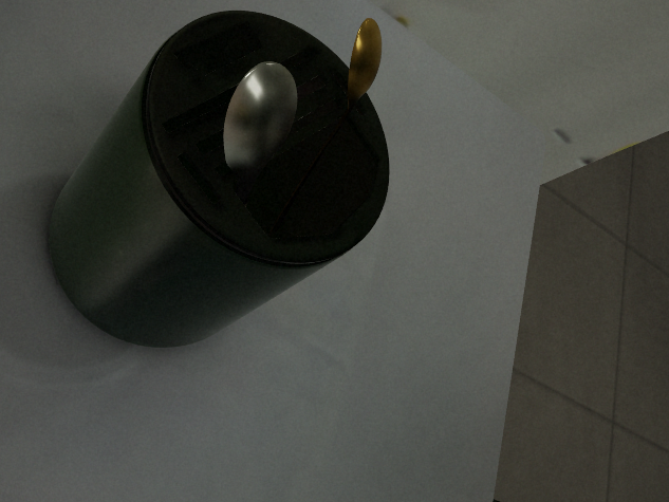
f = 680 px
more remote of the spot at (235, 113) and the spot at (337, 96): the spot at (337, 96)
distant one of the spot at (312, 209), the spot at (171, 173): the spot at (312, 209)
camera-to-gold spoon at (364, 45) distance: 13 inches
the spot at (337, 96) ↔ the spot at (268, 52) distance: 2 inches
the spot at (268, 52) range from camera: 15 inches
the spot at (183, 74) vs the spot at (116, 292) nearer: the spot at (183, 74)
